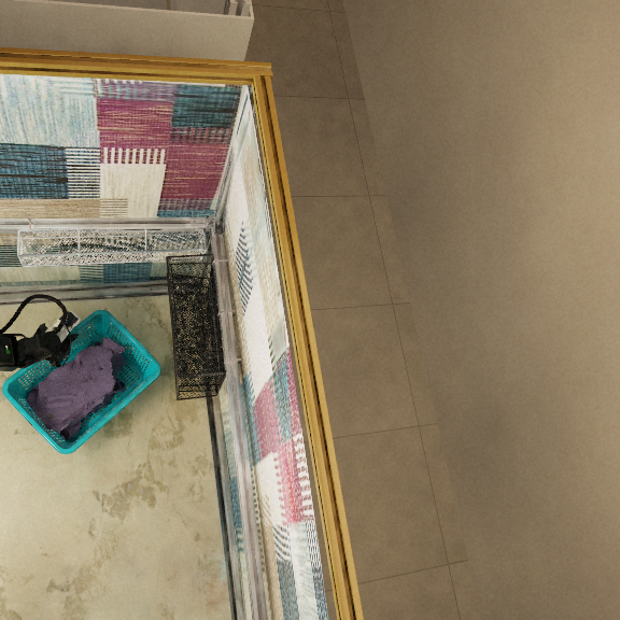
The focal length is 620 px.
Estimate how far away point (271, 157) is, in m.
1.068
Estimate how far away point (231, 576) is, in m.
1.758
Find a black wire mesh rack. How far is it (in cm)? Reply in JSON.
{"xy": [220, 378], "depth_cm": 169.2}
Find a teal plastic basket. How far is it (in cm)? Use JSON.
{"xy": [153, 368], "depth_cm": 177.6}
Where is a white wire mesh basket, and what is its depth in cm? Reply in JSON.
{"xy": [22, 254], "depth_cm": 151.5}
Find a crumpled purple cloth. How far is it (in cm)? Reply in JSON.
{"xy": [56, 409], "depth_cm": 170.6}
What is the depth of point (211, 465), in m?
1.812
